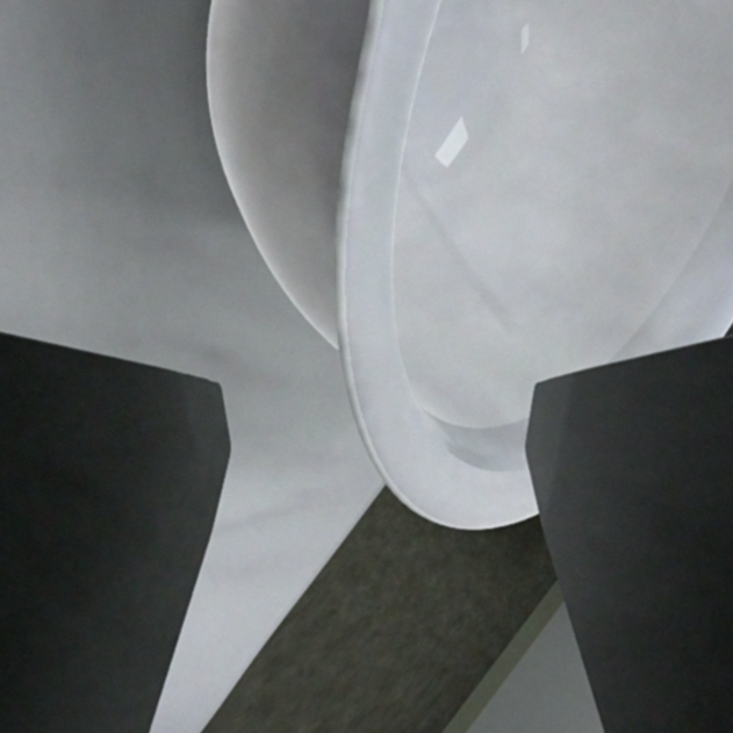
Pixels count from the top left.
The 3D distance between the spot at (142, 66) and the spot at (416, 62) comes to 0.132 meters.
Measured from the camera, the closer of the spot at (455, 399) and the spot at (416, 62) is the spot at (416, 62).
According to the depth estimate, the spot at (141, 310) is 0.244 meters from the camera.
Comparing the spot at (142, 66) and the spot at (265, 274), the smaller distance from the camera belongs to the spot at (142, 66).
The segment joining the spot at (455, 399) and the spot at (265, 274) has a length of 0.096 meters.
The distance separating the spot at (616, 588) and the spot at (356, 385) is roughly 0.069 meters.
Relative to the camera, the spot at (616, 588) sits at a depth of 0.063 meters.
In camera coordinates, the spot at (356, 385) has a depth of 0.125 meters.
